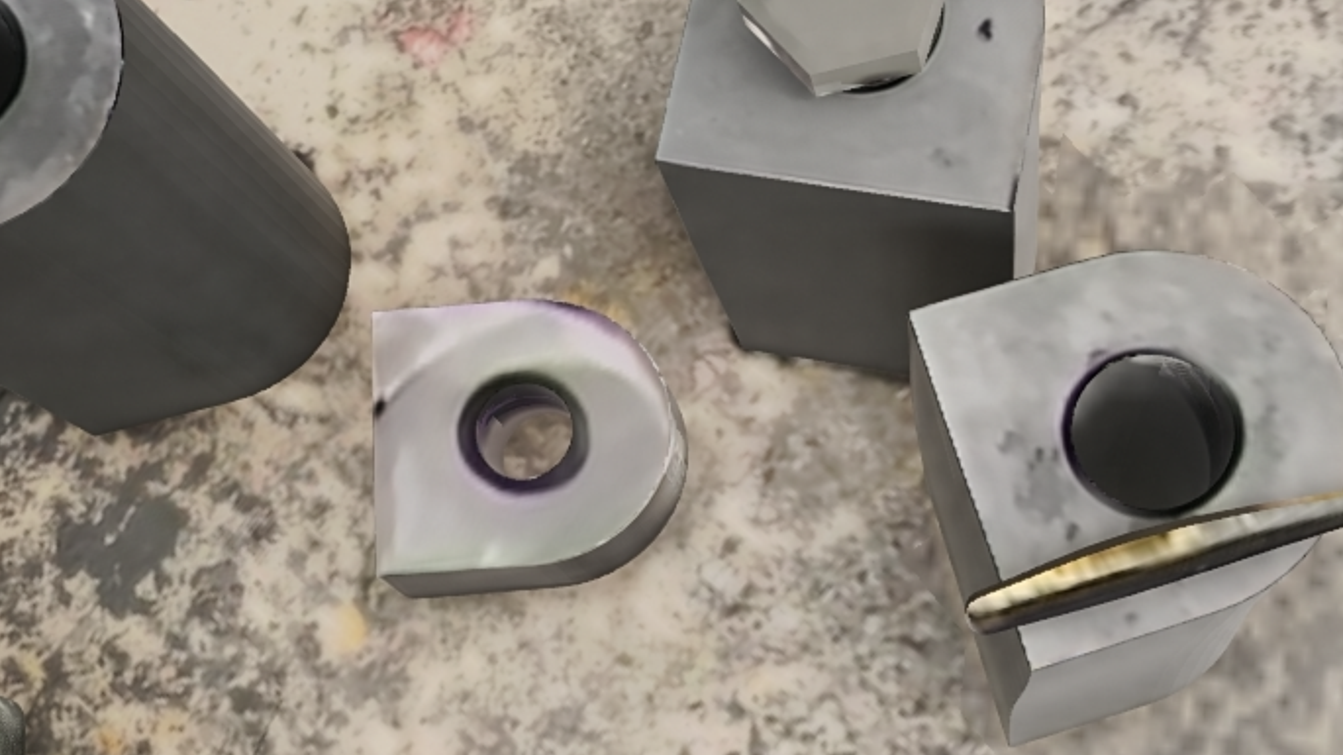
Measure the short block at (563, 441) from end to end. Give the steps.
True span ≈ 14.9 cm
Edge pixels: (372, 456), (685, 432)
Apparent span = sqrt((685 - 372)^2 + (456 - 432)^2) = 314 px
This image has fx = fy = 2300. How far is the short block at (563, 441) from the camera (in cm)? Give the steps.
Distance = focal length * true span / apparent span = 2300 * 14.9 / 314 = 109.1 cm
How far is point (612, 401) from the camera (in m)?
1.10
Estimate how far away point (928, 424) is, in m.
0.93
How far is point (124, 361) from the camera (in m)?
1.07
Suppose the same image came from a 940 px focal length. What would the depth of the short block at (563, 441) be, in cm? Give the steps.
Distance = focal length * true span / apparent span = 940 * 14.9 / 314 = 44.6 cm
